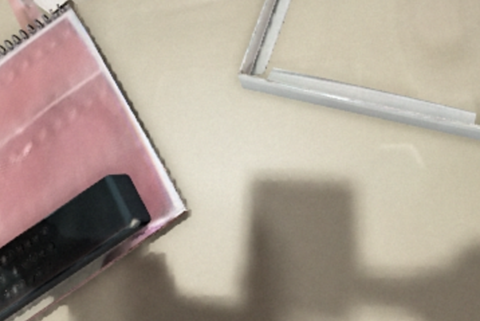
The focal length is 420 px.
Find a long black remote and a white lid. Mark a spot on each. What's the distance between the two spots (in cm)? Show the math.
Long black remote: pixel (83, 222), depth ≈ 29.8 cm
White lid: pixel (311, 92), depth ≈ 30.0 cm
Gap across the image ≈ 18.7 cm
Depth gap = 30.0 − 29.8 = 0.2 cm
Straight-line distance = √(gap across the image² + depth gap²) = √(18.7² + 0.2²) = 18.7 cm
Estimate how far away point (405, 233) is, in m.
0.272
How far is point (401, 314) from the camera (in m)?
0.259
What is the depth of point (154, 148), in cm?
32.9
